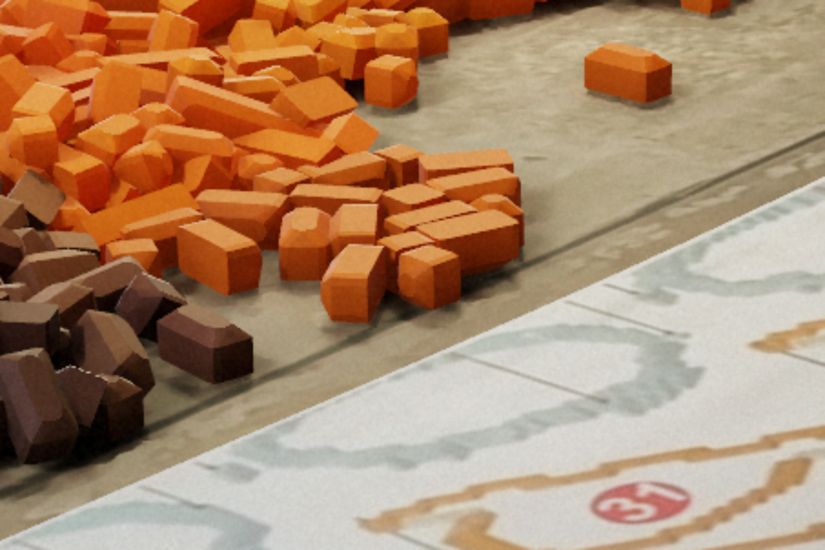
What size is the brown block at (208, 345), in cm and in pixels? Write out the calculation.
Real span ≈ 1.6 cm
Edges: (157, 320), (252, 368)
Span in the image = sqrt((252 - 157)^2 + (368 - 320)^2) = 106 px
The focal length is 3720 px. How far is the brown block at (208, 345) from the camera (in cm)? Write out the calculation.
Distance = focal length * real span / span in the image = 3720 * 1.6 / 106 = 56.2 cm
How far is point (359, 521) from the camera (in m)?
0.479
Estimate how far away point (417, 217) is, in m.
0.569
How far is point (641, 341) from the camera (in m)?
0.534
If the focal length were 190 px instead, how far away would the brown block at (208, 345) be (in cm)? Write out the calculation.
Distance = focal length * real span / span in the image = 190 * 1.6 / 106 = 2.9 cm
